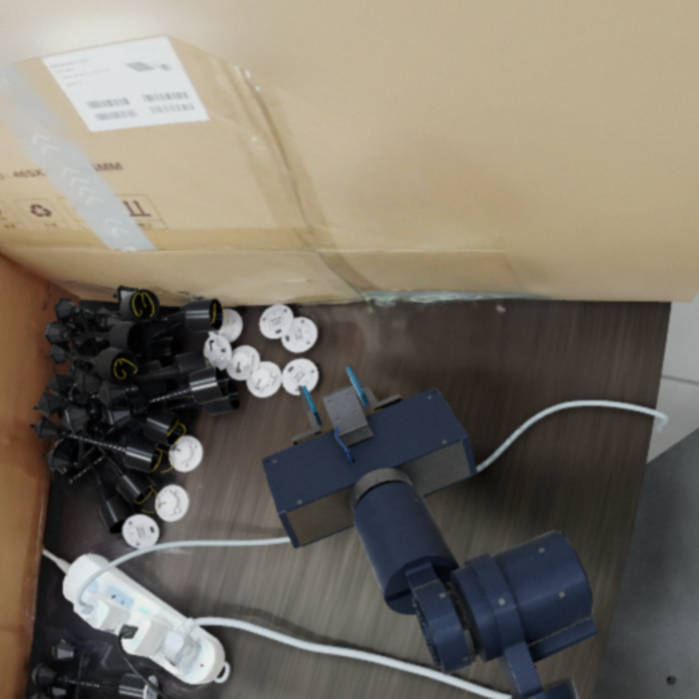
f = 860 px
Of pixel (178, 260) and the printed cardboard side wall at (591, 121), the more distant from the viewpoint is pixel (178, 260).
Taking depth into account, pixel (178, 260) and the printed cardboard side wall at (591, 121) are 40.8 centimeters apart.
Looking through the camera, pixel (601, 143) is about 54.9 centimeters away.
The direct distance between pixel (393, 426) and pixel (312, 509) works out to 9.7 centimeters.
